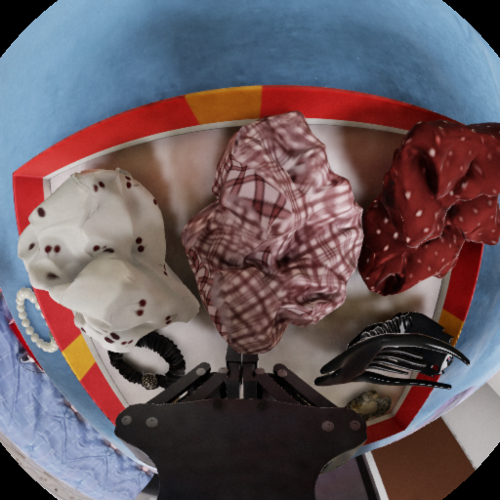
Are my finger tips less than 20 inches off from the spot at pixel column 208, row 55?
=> yes
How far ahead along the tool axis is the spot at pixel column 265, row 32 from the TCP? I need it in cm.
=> 0.9 centimeters
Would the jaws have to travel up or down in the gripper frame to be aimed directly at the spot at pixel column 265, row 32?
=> up
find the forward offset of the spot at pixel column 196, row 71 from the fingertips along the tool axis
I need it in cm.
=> 1.1 centimeters
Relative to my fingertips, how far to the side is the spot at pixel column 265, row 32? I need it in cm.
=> right by 1.2 centimeters
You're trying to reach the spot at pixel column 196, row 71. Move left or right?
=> left
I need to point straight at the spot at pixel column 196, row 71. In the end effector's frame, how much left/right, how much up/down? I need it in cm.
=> left by 2.5 centimeters, up by 15.5 centimeters
